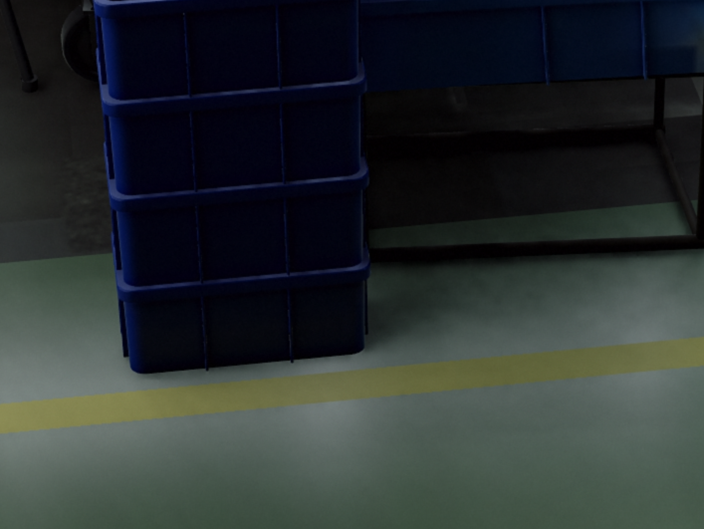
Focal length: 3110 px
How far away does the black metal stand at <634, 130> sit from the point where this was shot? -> 4.91 m
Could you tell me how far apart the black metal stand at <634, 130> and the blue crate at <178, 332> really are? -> 0.91 m
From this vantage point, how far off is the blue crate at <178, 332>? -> 4.41 m
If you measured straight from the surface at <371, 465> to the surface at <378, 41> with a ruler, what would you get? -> 0.60 m
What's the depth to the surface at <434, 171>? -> 4.86 m
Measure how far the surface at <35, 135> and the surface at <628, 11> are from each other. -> 1.08 m
